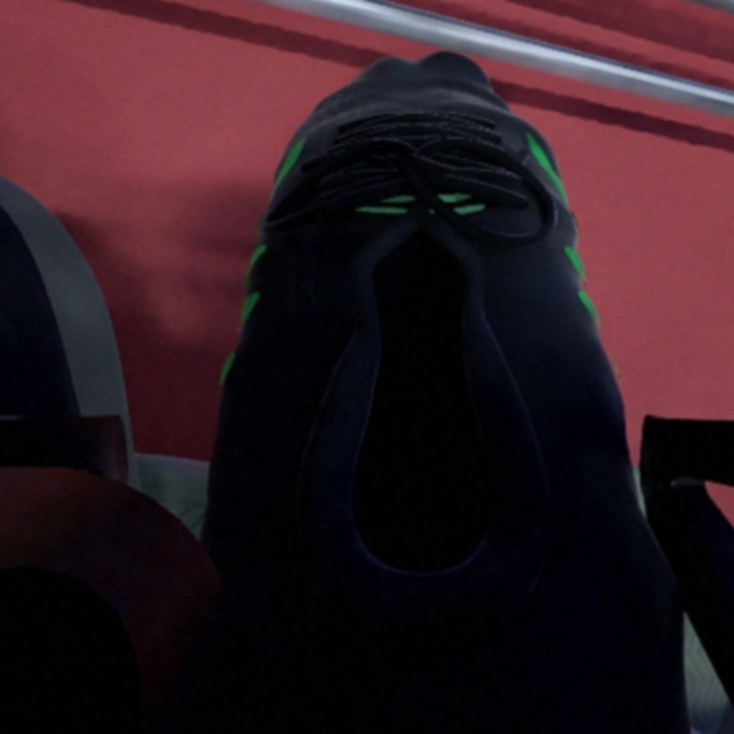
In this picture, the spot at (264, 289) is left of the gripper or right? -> left
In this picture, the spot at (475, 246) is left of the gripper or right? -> right
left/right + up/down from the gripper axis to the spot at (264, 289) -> left by 2.5 cm and up by 2.8 cm
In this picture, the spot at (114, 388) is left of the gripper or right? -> left
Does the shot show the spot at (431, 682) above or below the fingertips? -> below
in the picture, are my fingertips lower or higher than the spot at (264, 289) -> lower
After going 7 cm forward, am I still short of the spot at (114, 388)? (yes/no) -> no
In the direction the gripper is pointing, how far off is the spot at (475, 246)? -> about 1.2 cm
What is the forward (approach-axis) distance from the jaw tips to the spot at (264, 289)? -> about 1.8 cm
